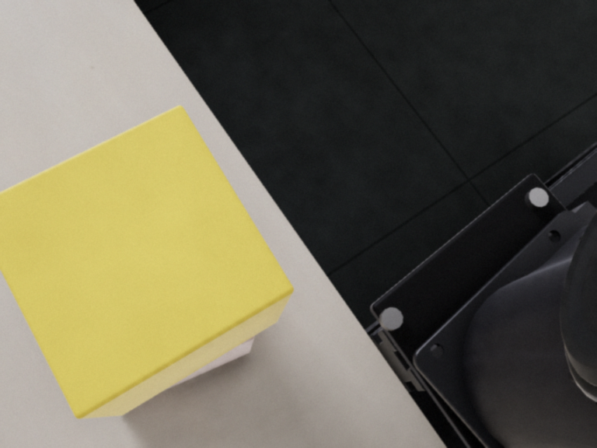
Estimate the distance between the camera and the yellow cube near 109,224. Roughly 15.6 cm.
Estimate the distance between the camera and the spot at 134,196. Roughly 15.9 cm.
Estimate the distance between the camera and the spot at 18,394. Roughly 25.4 cm.
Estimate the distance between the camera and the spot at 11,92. Roughly 29.1 cm.
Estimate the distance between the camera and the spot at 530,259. Roughly 24.9 cm.
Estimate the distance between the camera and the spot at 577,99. Roughly 120.5 cm.
